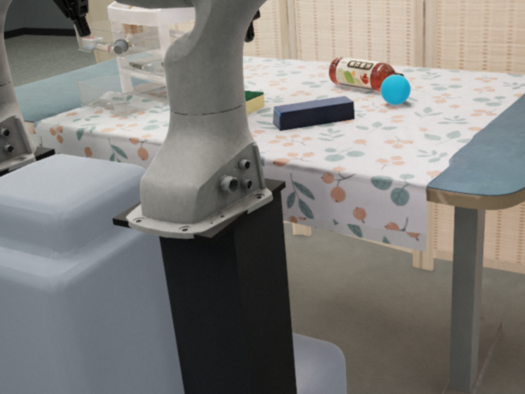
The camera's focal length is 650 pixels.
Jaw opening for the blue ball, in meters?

0.06 m.

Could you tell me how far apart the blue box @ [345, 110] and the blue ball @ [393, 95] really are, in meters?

0.12 m.

